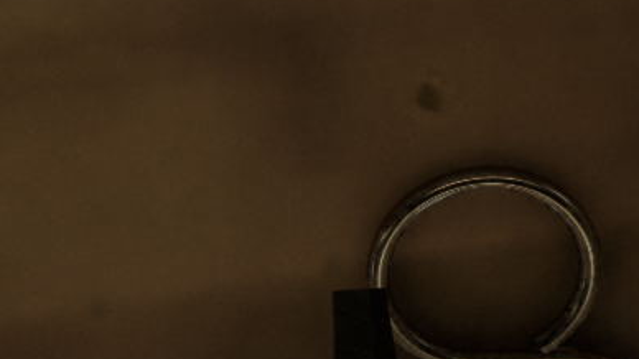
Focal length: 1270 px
Tell me how far into the scene the metal wire hook at (564, 200) sits, measured from the camera. Approx. 18.8 cm
please estimate depth for pixel (361, 165) Approx. 18.9 cm
depth of pixel (139, 302) Approx. 19.9 cm
Depth reading at pixel (213, 173)? Approx. 18.9 cm
Does pixel (374, 91) sit beyond the 30 cm mark from the camera? Write 1 for yes and 0 for no. 0
Estimate the camera's range to pixel (572, 46). Approx. 18.0 cm
